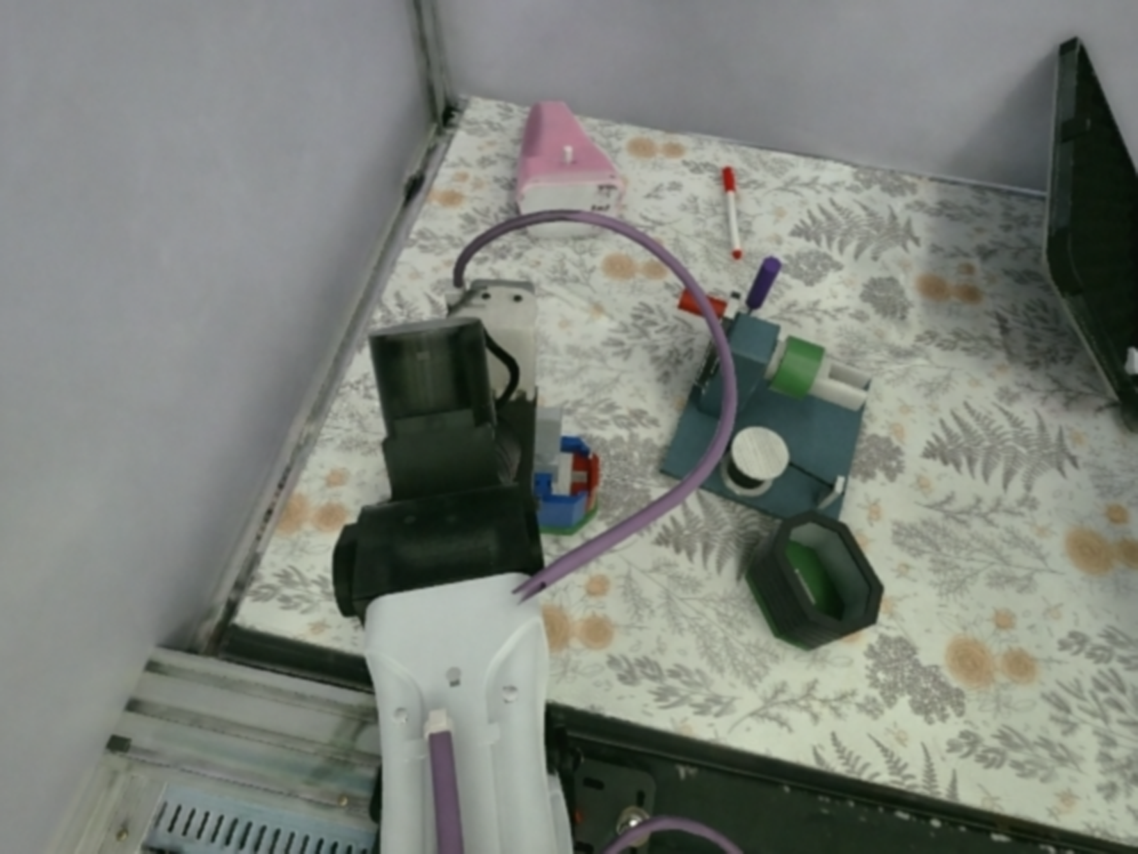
**What's the grasp width for the octagonal container?**
about 10.0 cm

